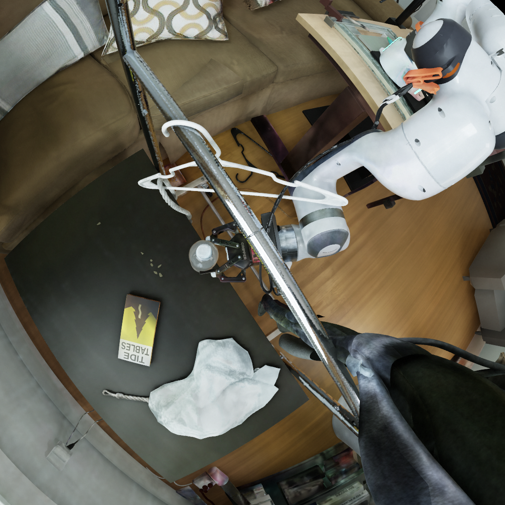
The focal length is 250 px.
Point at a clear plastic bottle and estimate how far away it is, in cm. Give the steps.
Position in the image: (205, 264)
Endpoints: (189, 260), (218, 250)
Size in pixels = √((218 - 189)² + (260 - 250)²) = 31 px
Actual size ≈ 6.0 cm
Depth = focal length · actual size / size in pixels = 250 · 6.0 / 31 = 48.4 cm
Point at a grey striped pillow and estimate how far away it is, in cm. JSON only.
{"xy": [55, 53], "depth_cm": 48.7}
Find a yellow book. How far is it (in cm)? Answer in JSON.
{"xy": [142, 348], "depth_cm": 60.3}
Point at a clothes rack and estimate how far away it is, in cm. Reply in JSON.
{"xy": [266, 257], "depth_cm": 25.5}
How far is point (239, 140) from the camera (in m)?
1.15
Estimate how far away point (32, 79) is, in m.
0.51
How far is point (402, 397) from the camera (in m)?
0.17
